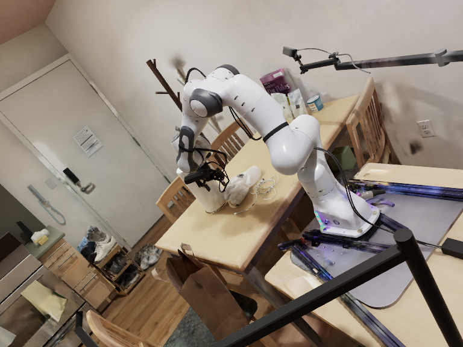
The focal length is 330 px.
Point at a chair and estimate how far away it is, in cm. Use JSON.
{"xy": [170, 195], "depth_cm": 221.1}
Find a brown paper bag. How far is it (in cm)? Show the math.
Location: (208, 292)
Endpoints: (190, 306), (219, 278)
Size in the image = √((219 - 190)² + (306 - 278)²) = 40 px
Physical size ≈ 16.1 cm
Depth = focal length × physical size / size in the image = 330 × 16.1 / 40 = 132.8 cm
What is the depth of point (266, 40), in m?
2.131
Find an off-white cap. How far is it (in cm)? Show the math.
Location: (237, 187)
Endpoints: (232, 178), (248, 189)
Size in the image = √((248 - 232)² + (189 - 178)²) = 19 px
Physical size ≈ 10.7 cm
Depth = focal length × physical size / size in the image = 330 × 10.7 / 19 = 185.8 cm
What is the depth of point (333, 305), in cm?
100.3
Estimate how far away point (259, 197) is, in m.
1.669
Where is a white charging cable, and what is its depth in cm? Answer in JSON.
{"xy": [262, 181], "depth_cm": 176.4}
